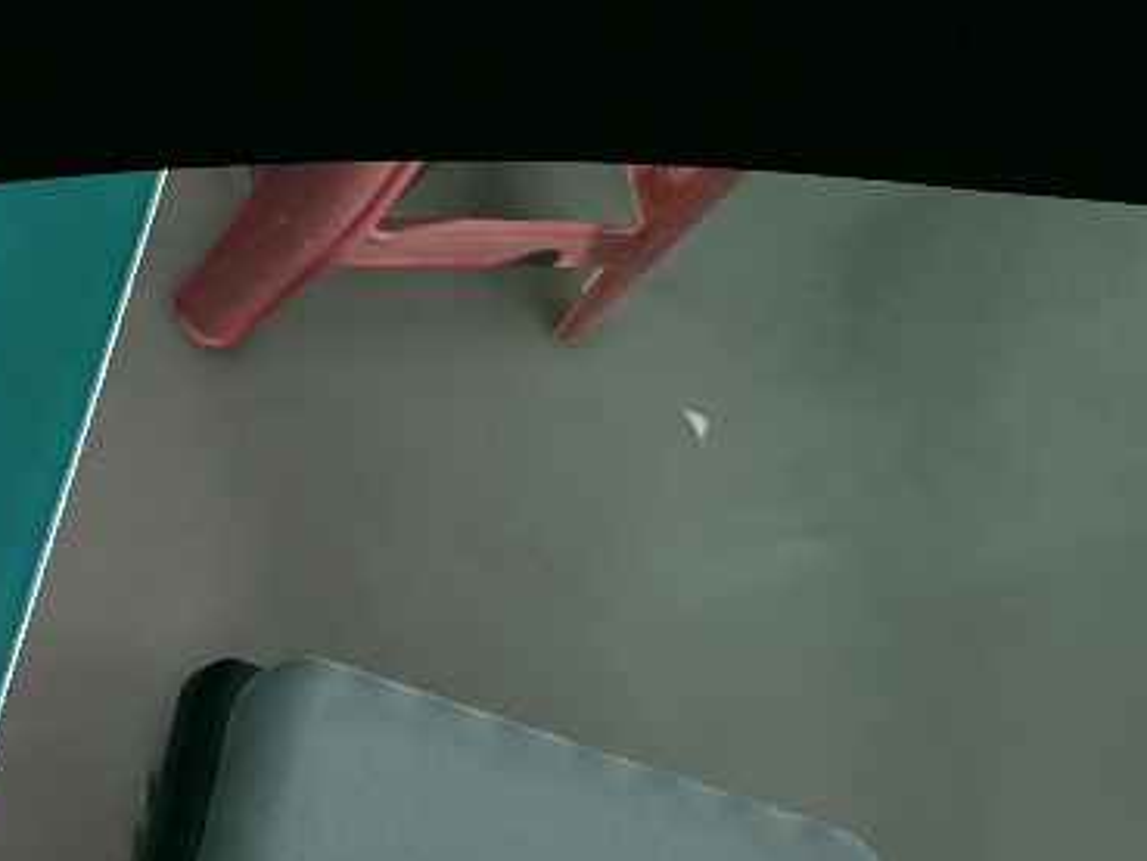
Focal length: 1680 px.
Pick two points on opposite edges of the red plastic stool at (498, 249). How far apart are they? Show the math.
Physical size ≈ 33.8 cm
Endpoints: (208, 254), (677, 246)
Size in the image = √((677 − 208)² + (254 − 246)²) = 469 px
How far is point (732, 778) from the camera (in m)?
1.323
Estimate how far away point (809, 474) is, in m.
1.443
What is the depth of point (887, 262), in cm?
155.8
